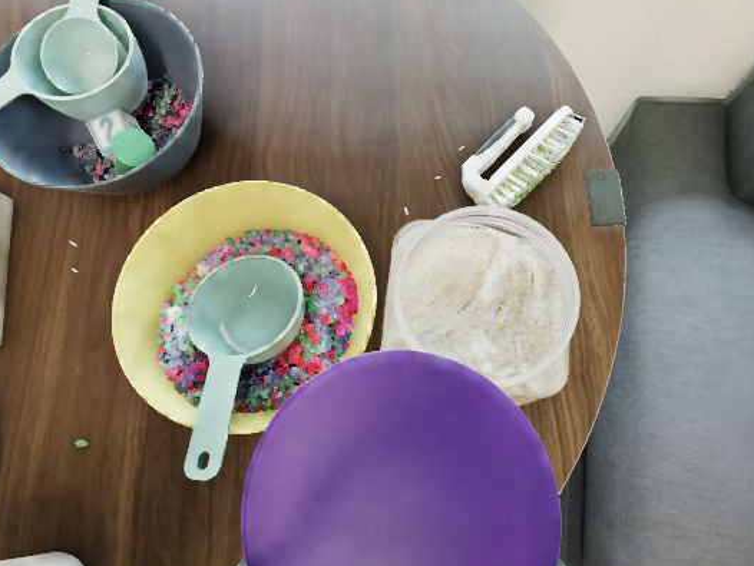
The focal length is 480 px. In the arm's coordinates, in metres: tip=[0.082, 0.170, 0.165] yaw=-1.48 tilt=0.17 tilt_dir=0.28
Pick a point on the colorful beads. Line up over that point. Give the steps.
Colorful beads: pixel (330, 325)
Going straight down, the gripper lands at: (408, 496)
Gap right in the image ≈ -0.056 m
Gap up in the image ≈ 0.121 m
Image right, in the arm's axes = (cos(yaw), sin(yaw)) = (cos(-1.48), sin(-1.48)) = (0.091, -0.996)
Image up, in the arm's axes = (-sin(yaw), cos(yaw)) = (0.996, 0.091)
Move = gap right × image right + gap up × image up = -0.056 × (0.091, -0.996) + 0.121 × (0.996, 0.091) = (0.115, 0.067) m
Goal = tip + move = (0.082, 0.170) + (0.115, 0.067) = (0.197, 0.237) m
Length of the move = √(0.115² + 0.067²) = 0.133 m
Already lined up (within 0.02 m)? 0.133 ≥ 0.02, so no
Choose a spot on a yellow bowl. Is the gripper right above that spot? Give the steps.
Yellow bowl: pixel (134, 305)
Going straight down, the gripper lands at: (408, 496)
Gap right in the image ≈ -0.188 m
Gap up in the image ≈ 0.131 m
Image right, in the arm's axes = (cos(yaw), sin(yaw)) = (cos(-1.48), sin(-1.48)) = (0.091, -0.996)
Image up, in the arm's axes = (-sin(yaw), cos(yaw)) = (0.996, 0.091)
Move = gap right × image right + gap up × image up = -0.188 × (0.091, -0.996) + 0.131 × (0.996, 0.091) = (0.113, 0.199) m
Goal = tip + move = (0.082, 0.170) + (0.113, 0.199) = (0.195, 0.369) m
Length of the move = √(0.113² + 0.199²) = 0.229 m
Lined up (within 0.02 m)? 0.229 ≥ 0.02, so no
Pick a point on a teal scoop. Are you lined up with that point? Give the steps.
Teal scoop: pixel (251, 325)
Going straight down, the gripper lands at: (408, 496)
Gap right in the image ≈ -0.115 m
Gap up in the image ≈ 0.122 m
Image right, in the arm's axes = (cos(yaw), sin(yaw)) = (cos(-1.48), sin(-1.48)) = (0.091, -0.996)
Image up, in the arm's axes = (-sin(yaw), cos(yaw)) = (0.996, 0.091)
Move = gap right × image right + gap up × image up = -0.115 × (0.091, -0.996) + 0.122 × (0.996, 0.091) = (0.111, 0.126) m
Goal = tip + move = (0.082, 0.170) + (0.111, 0.126) = (0.193, 0.296) m
Length of the move = √(0.111² + 0.126²) = 0.168 m
Lined up (within 0.02 m)? 0.168 ≥ 0.02, so no
